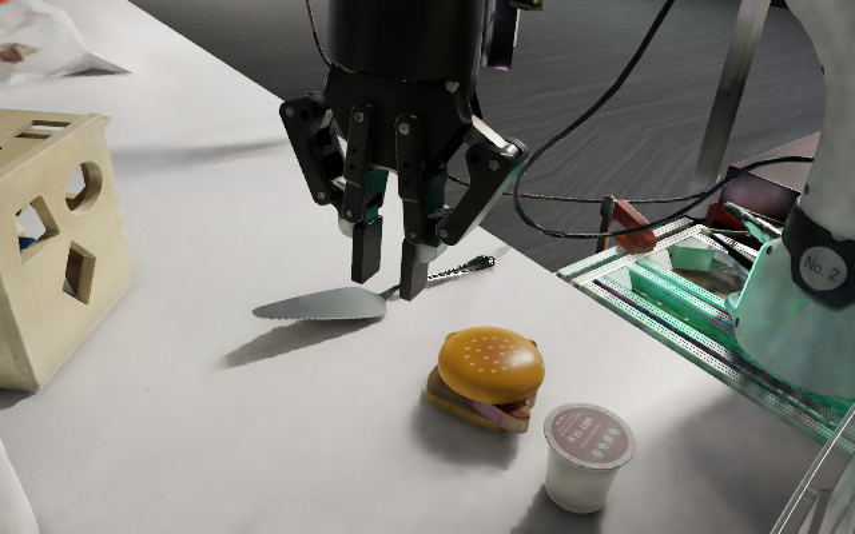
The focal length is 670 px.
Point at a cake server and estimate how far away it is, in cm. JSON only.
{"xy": [352, 307], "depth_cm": 52.5}
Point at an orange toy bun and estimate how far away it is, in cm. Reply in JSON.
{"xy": [502, 379], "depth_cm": 42.0}
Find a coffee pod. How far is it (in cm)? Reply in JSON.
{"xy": [603, 442], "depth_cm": 36.6}
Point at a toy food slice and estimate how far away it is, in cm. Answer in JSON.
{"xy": [448, 401], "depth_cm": 44.1}
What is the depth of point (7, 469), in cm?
31.6
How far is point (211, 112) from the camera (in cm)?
91.0
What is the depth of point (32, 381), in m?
0.435
